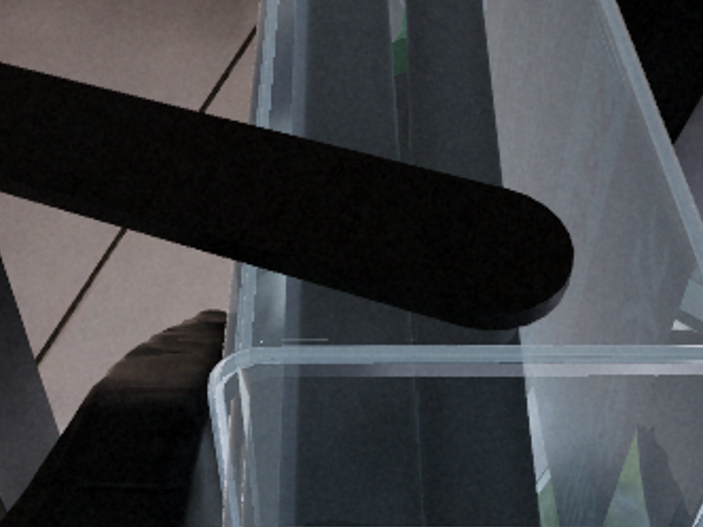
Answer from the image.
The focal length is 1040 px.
Prompt: I want to know how far the spot at pixel [24, 248] is from the camera. Use a full sentence.
Response: Looking through the camera, the spot at pixel [24, 248] is about 17.9 centimetres away.

Prompt: Distance of the spot at pixel [219, 206] from camera < 3.9 centimetres?
Response: no

Prompt: Which of the spot at pixel [502, 280] and the spot at pixel [106, 356] is at the front, depth-wise? Use a full sentence.
Response: In the comparison between the spot at pixel [502, 280] and the spot at pixel [106, 356], the closer to the camera is the spot at pixel [502, 280].

Prompt: Does the spot at pixel [377, 191] sit beyond the 10 centimetres mark from the camera?
Response: no

Prompt: What's the range from the camera to the spot at pixel [447, 233]? Use a full sentence.
Response: From the viewpoint of this photo, the spot at pixel [447, 233] is 7.4 centimetres away.

Prompt: Kindly provide the distance between the spot at pixel [333, 288] and the spot at pixel [219, 206]. Use a full sentence.
Response: Taking depth into account, the spot at pixel [333, 288] and the spot at pixel [219, 206] are 1.1 centimetres apart.

Prompt: How much distance separates the camera from the spot at pixel [333, 288]? Use a full sentence.
Response: The spot at pixel [333, 288] appears at a camera distance of 7.3 centimetres.

